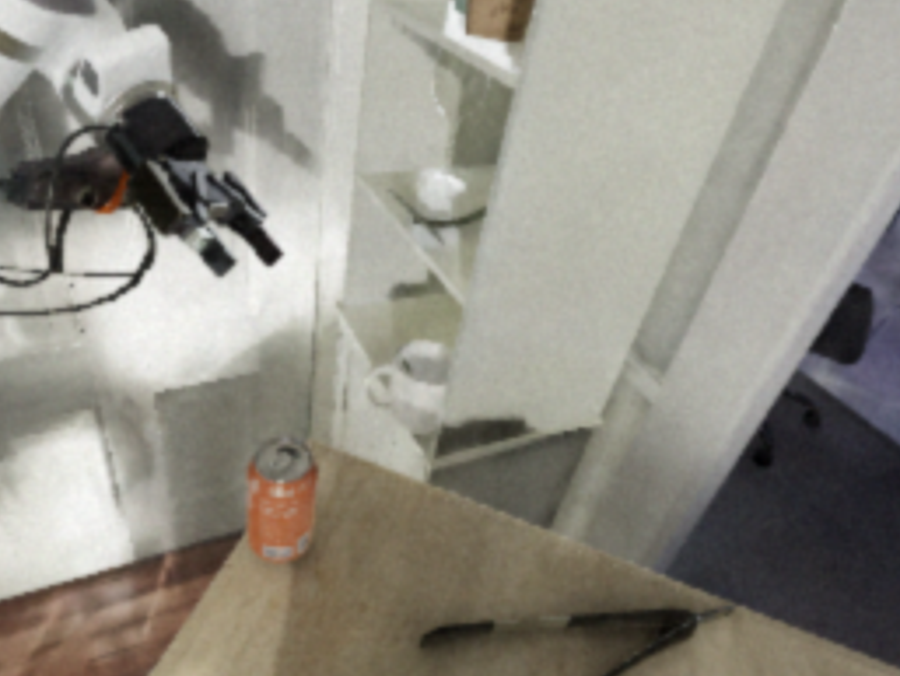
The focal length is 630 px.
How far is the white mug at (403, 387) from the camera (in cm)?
87.5
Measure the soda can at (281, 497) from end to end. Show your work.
Actual size ~ 12.5 cm
Edge pixels: (281, 437), (281, 563)
Size in pixels = 563 - 437 = 126 px
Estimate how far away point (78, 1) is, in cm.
49.2
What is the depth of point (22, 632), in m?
1.39
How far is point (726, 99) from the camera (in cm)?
66.6
